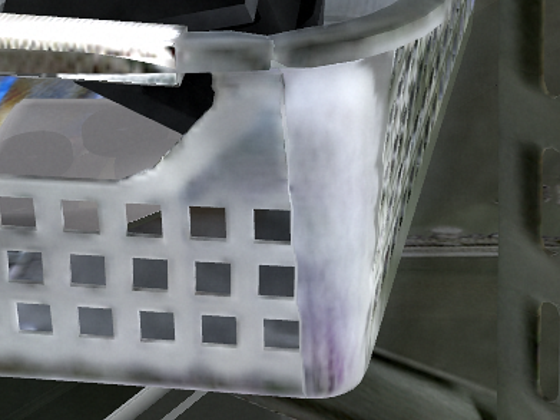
[request] Say the depth of point column 310, row 337.
[reply] 23.9 inches
[request] What's the range from the camera to point column 406, row 215?
[reply] 26.7 inches
[request] In this picture, how far from the camera is point column 368, row 118?
[reply] 22.9 inches
[request] Work out how far point column 288, row 168 is from the camera's viewpoint.
[reply] 22.8 inches
[request] i need the depth for point column 337, row 59
[reply] 21.6 inches
